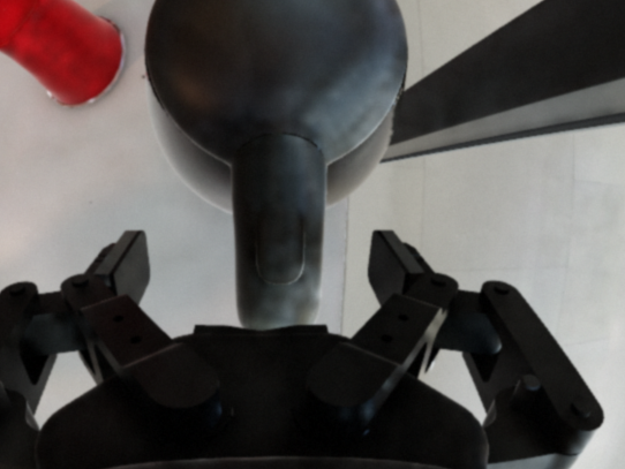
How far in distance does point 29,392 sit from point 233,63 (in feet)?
0.416

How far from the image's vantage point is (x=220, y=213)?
356 millimetres

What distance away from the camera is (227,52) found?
0.137m

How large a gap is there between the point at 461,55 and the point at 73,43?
29.5 cm

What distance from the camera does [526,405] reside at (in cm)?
7.3

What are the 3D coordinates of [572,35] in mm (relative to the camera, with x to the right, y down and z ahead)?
(119, -86, 140)

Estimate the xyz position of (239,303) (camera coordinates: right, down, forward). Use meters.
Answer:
(-0.030, 0.029, 0.166)

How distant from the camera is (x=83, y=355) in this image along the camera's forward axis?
0.098 metres

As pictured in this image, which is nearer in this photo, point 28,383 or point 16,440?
point 16,440

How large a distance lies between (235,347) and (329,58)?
0.110 metres

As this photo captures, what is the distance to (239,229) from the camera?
153 mm

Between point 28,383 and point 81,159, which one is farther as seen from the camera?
point 81,159

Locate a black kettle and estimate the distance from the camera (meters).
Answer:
(234, 115), 0.143 meters

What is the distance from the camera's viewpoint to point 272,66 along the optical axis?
0.138 m

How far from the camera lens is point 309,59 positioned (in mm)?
140

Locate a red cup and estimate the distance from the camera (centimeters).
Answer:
(82, 48), 26.8 centimeters

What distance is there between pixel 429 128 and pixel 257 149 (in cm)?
21.6

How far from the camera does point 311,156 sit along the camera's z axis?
0.150m

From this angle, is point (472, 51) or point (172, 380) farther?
point (472, 51)
